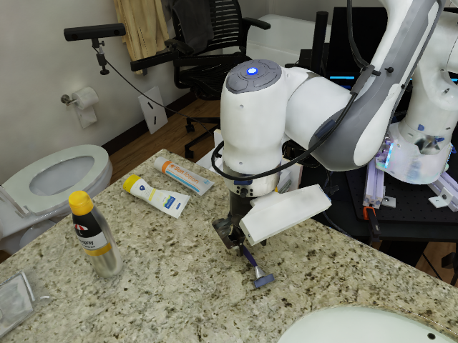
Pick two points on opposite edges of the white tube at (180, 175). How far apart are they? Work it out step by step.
True size ~ 13.0 cm
Edges: (162, 167), (208, 189)
Size in pixels = sqrt((208 - 162)**2 + (189 - 167)**2) = 51 px
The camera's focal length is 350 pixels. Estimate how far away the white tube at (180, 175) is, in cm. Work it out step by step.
Depth = focal length * true size / size in pixels = 350 * 13.0 / 51 = 89.2 cm
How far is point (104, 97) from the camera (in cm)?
211.0
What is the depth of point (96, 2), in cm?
184.5
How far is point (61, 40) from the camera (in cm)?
176.6
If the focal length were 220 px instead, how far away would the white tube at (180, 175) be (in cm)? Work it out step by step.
Depth = focal length * true size / size in pixels = 220 * 13.0 / 51 = 56.1 cm
